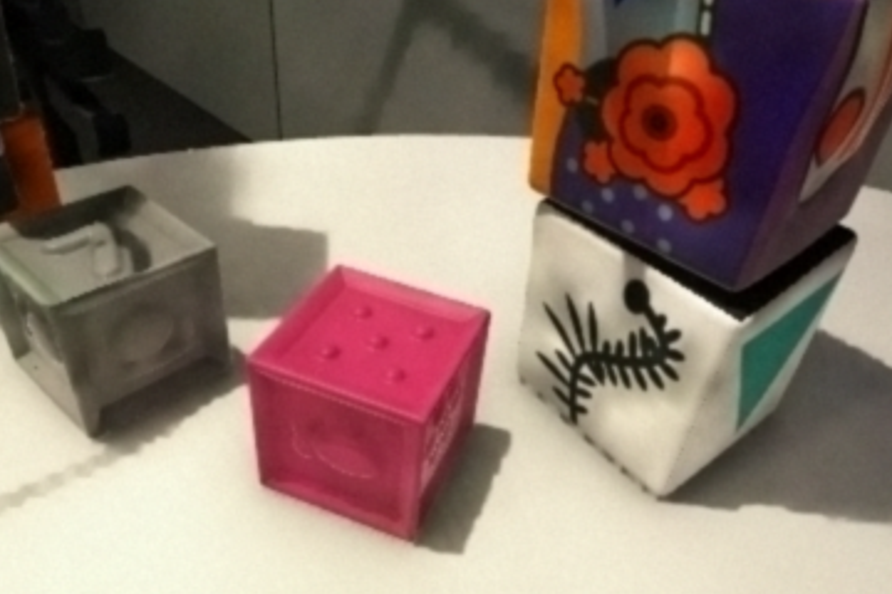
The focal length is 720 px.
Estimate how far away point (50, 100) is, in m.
0.434
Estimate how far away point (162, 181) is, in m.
0.369
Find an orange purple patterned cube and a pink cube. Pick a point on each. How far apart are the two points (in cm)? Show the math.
Orange purple patterned cube: pixel (722, 97), depth ≈ 16.9 cm
Pink cube: pixel (340, 382), depth ≈ 19.3 cm
Offset across the image ≈ 11.6 cm
Depth offset = 19.3 − 16.9 = 2.4 cm
Straight-line distance = √(offset across the image² + depth offset²) = √(11.6² + 2.4²) = 11.8 cm
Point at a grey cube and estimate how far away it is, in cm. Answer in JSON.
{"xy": [75, 308], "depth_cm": 20.6}
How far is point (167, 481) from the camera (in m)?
0.225
